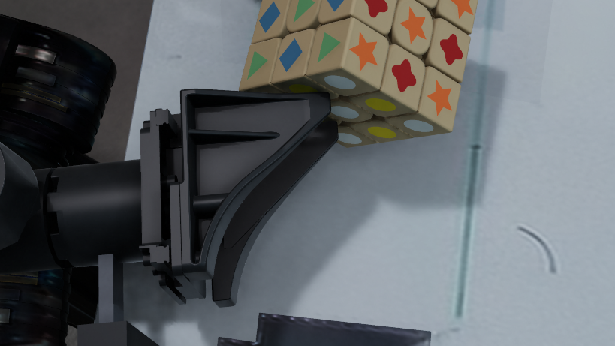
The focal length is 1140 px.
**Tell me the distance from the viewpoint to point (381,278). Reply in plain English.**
Approximately 69.7 cm.

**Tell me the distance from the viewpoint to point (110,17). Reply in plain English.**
Approximately 158.1 cm.

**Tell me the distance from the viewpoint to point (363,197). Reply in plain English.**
Approximately 71.2 cm.

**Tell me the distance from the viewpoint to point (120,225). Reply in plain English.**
Approximately 61.1 cm.

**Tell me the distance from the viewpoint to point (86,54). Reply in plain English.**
Approximately 99.1 cm.

